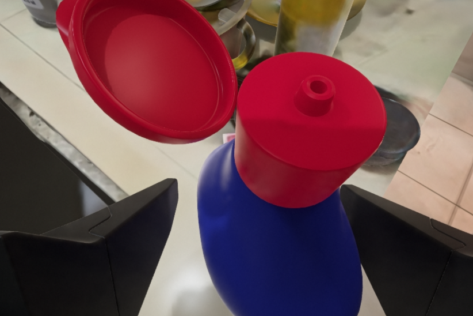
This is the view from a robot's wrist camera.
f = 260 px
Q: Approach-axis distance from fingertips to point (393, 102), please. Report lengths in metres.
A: 0.227m
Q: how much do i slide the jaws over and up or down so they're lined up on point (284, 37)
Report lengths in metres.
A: 0.045m right; 0.074m up
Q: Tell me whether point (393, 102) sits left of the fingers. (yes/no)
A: no
